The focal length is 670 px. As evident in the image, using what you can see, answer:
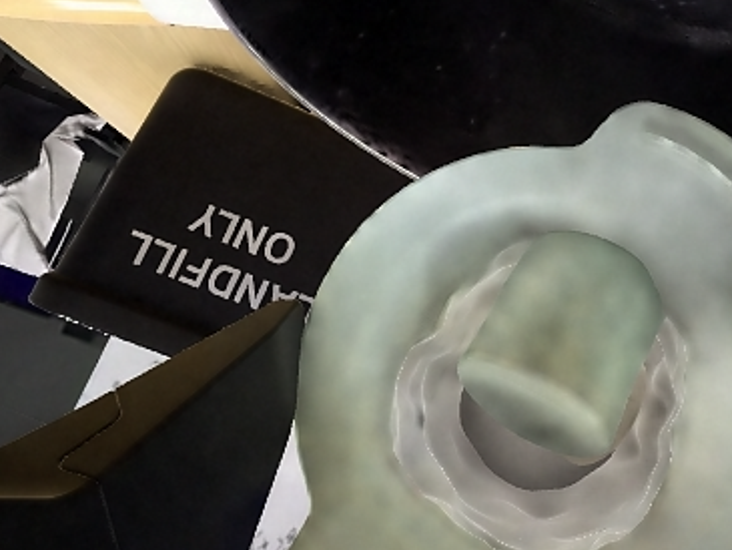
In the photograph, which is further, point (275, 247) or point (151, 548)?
point (275, 247)

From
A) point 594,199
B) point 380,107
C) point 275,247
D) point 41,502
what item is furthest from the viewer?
point 275,247

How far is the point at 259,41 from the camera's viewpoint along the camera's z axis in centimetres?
13.8

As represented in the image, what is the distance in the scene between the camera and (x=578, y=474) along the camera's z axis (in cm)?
15.4

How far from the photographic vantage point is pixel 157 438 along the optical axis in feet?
0.24

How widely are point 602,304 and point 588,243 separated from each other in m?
0.01

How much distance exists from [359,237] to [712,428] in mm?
64

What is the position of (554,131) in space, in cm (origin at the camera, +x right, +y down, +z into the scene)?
(5.5, -4.2, 18.8)

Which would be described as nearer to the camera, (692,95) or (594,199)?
(594,199)

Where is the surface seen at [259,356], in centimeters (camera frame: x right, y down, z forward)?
(-1.4, 1.0, 9.3)

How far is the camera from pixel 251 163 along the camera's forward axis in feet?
1.34

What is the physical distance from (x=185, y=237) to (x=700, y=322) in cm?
33.6

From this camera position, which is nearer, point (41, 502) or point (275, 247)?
point (41, 502)

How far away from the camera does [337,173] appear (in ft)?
1.35

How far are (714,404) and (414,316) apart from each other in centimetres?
5.2

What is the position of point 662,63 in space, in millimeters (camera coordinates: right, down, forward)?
(90, -64, 186)

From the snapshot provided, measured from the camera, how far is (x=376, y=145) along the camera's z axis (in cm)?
17.2

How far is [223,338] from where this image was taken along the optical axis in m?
0.10

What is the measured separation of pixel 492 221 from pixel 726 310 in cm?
4.2

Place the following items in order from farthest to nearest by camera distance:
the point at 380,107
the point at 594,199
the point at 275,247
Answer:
the point at 275,247, the point at 380,107, the point at 594,199

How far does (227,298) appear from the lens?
0.40m

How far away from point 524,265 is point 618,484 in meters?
0.06

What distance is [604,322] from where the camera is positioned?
105 millimetres
